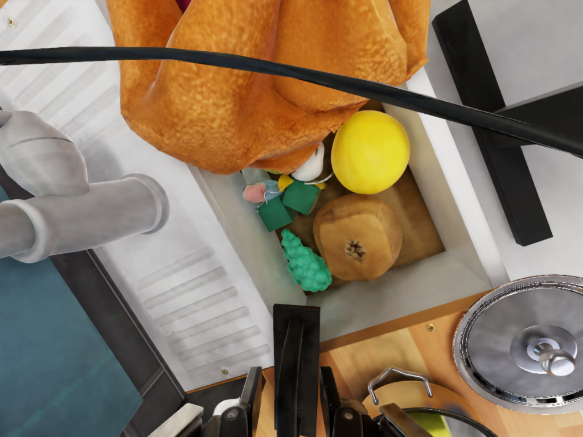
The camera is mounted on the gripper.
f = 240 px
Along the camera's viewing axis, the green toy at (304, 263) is 24.8 centimeters out.
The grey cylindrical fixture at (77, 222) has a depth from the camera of 12.4 centimeters.
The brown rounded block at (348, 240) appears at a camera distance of 19.9 centimeters.
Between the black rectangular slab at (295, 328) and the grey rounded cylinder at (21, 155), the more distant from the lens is the black rectangular slab.
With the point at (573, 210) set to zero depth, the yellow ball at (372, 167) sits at -44.8 centimeters.
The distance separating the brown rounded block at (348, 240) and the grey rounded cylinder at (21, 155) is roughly 20.2 centimeters.
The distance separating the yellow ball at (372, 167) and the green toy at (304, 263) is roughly 11.9 centimeters.
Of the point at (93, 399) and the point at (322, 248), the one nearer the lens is the point at (93, 399).
